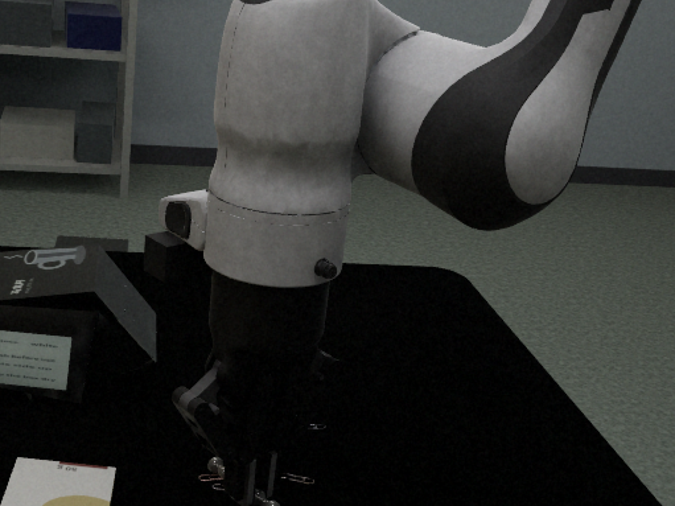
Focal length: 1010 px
1. what's the gap in depth from the spot at <431, 172> to the spot at <172, 200>
0.086 m
2. Is the dark grey cardboard box seen at <45, 341> less than 2 m from the camera? Write 1 for yes and 0 for no.
1
3. What is the Euclidean distance between the dark grey cardboard box seen at <45, 341> and the spot at <406, 128>?
0.390 m
4. Depth reading at the spot at <406, 128>?
0.580 m
5. Compute the depth of the spot at <519, 218> in camera coordinates.
0.581 m
